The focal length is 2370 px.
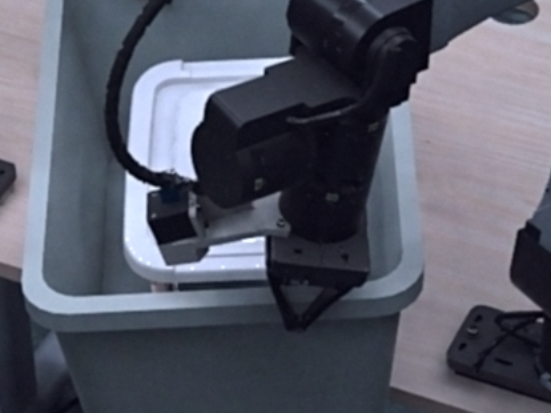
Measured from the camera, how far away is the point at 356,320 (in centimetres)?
165.4

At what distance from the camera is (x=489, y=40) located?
2217 mm

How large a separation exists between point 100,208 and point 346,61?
52.3 cm

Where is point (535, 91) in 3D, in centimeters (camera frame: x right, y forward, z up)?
(23.5, 215.8, 10.4)

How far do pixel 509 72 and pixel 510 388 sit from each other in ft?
1.348

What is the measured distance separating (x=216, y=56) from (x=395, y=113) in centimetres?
24.7

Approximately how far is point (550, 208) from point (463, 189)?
1.049 ft

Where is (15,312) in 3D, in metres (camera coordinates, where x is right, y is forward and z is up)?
(-0.280, 2.547, -0.114)

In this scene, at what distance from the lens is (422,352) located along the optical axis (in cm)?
190.2

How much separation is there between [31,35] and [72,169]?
42.9 centimetres

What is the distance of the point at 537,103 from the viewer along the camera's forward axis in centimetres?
214.5

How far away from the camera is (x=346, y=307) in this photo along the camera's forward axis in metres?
1.625

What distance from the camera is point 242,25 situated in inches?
76.39

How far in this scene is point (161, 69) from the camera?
73.76 inches

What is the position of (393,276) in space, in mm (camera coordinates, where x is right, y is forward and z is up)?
(81, 1633, -48)

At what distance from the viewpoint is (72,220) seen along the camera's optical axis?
179.8cm

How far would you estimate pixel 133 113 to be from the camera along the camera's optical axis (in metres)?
1.836

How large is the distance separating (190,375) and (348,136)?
28.0 centimetres
